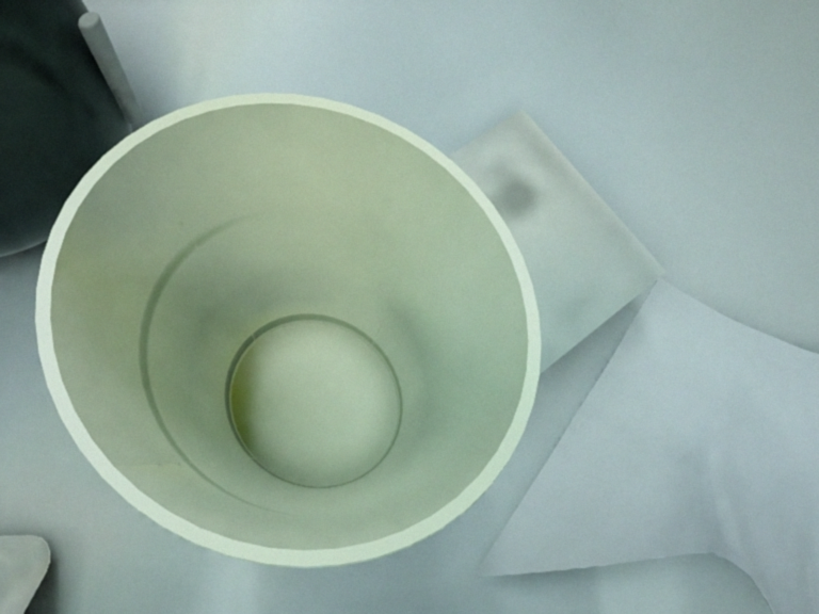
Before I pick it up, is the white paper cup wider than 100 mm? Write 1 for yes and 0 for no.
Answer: 0
